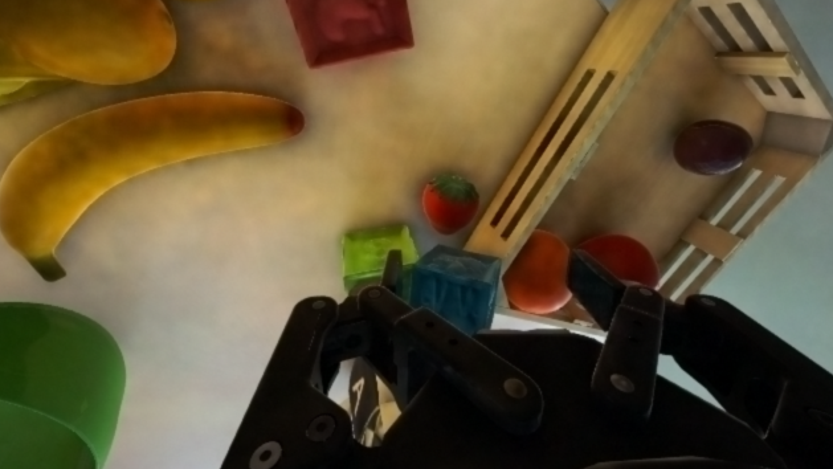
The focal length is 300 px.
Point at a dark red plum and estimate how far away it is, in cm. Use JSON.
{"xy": [706, 137], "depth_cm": 26.1}
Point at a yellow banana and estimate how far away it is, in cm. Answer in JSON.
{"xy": [47, 207], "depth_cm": 15.7}
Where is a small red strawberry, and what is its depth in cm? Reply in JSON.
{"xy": [456, 208], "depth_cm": 21.7}
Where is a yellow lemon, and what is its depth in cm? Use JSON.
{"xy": [44, 3], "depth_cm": 11.5}
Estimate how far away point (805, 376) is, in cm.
7.5
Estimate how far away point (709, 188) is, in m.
0.346
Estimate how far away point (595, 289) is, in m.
0.132
